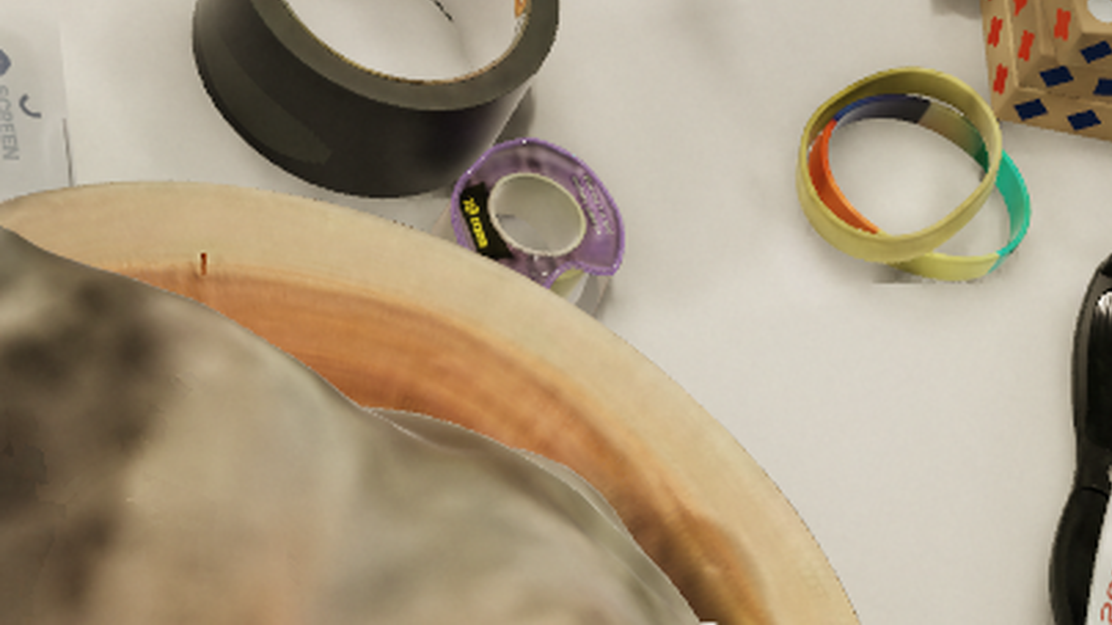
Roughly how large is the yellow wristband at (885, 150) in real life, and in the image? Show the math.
Physical span ≈ 5.9 cm
Edge pixels: (831, 96), (963, 228)
Span in the image = √((963 - 831)² + (228 - 96)²) = 187 px
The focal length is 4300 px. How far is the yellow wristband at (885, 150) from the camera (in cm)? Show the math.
Depth = focal length × physical span / span in the image = 4300 × 5.9 / 187 = 135.7 cm
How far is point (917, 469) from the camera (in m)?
1.264
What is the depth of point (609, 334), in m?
1.159
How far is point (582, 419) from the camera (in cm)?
113.8
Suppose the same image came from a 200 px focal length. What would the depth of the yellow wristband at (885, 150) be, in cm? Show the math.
Depth = focal length × physical span / span in the image = 200 × 5.9 / 187 = 6.3 cm
